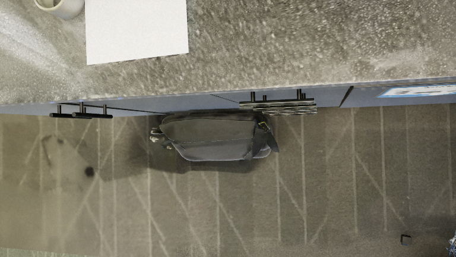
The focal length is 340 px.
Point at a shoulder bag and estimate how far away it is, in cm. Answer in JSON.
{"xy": [196, 137], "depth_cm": 130.3}
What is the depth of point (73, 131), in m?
1.74
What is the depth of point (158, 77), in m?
0.65
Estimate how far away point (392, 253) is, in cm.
131.1
